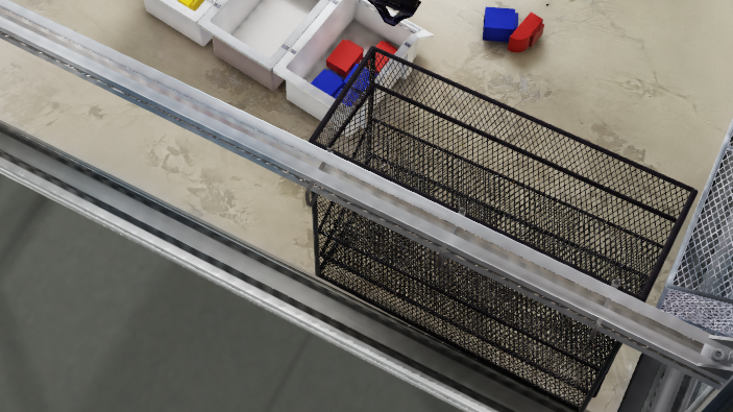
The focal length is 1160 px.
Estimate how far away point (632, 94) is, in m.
1.465
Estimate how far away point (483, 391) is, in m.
1.327
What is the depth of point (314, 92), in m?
1.399
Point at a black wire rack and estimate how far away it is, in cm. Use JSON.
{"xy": [667, 246], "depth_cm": 96.4}
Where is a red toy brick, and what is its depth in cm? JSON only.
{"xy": [528, 27], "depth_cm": 148.4}
